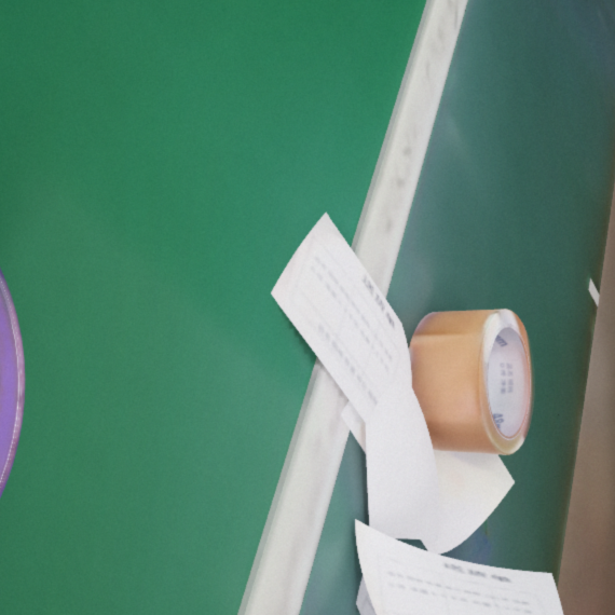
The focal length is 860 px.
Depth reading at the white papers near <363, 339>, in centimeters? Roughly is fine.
55cm
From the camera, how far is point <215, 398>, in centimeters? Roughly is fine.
45cm
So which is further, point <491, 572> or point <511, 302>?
Point <511, 302>
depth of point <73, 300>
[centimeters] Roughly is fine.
37cm
